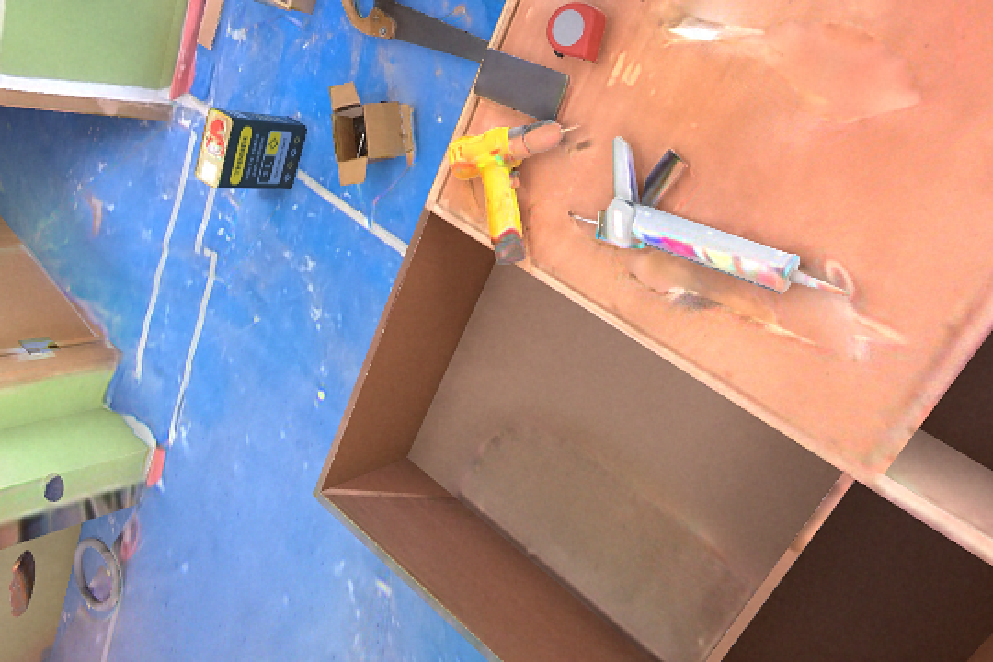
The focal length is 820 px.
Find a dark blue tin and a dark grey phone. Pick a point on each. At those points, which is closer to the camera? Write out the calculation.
Dark blue tin: at (238, 157), depth ~ 189.0 cm
Dark grey phone: at (543, 103), depth ~ 125.8 cm
Comparison: 125.8 < 189.0
Closer to the camera: dark grey phone
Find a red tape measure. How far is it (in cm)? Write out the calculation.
Location: (585, 32)
Edge pixels: (548, 24), (603, 37)
Size in pixels = sqrt((603 - 548)**2 + (37 - 24)**2) = 57 px
Physical size ~ 8.1 cm
Distance = focal length * physical size / size in pixels = 820 * 8.1 / 57 = 116.5 cm
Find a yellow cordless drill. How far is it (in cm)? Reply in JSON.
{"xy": [510, 146], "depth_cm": 125.7}
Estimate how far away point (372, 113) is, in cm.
178.6
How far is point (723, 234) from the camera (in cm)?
109.8
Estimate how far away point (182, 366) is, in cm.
242.4
